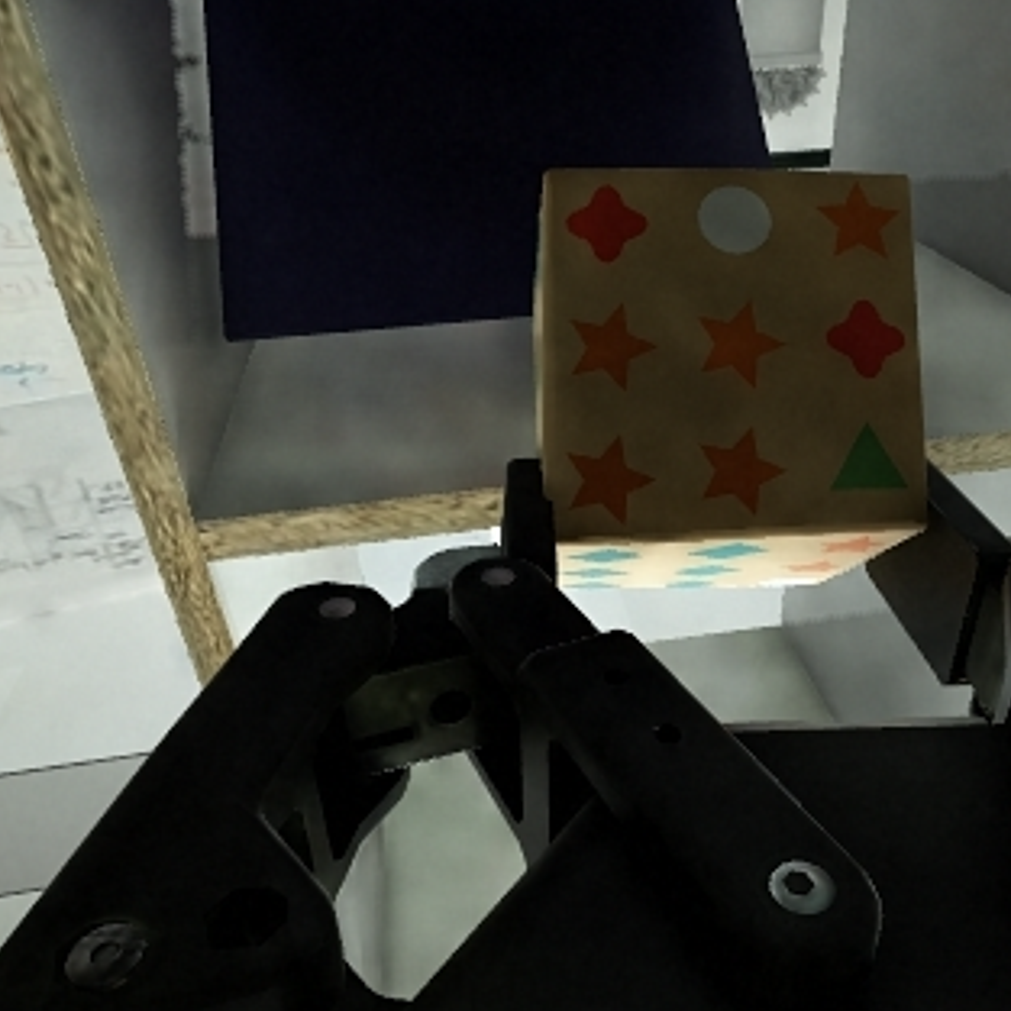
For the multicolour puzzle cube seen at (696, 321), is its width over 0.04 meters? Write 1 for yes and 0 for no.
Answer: 1
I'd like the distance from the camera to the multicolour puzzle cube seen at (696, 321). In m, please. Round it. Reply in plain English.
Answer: The depth is 0.14 meters.
